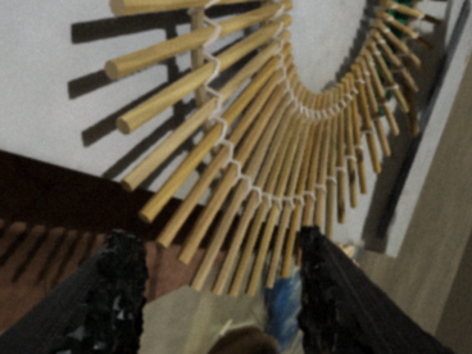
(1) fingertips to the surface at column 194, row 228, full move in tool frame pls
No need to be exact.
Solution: 1cm left; 6cm down; 8cm forward
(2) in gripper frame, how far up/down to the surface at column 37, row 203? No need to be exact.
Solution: 15cm down
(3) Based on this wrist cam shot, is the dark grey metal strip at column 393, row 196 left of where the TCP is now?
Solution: Nope
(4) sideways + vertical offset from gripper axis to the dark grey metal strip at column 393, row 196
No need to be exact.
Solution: 16cm right; 23cm down
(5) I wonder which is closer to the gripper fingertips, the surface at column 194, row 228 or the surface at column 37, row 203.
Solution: The surface at column 194, row 228
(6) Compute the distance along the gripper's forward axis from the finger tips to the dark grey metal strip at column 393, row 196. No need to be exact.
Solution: Approx. 32cm
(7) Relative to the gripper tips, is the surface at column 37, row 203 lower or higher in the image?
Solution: Higher
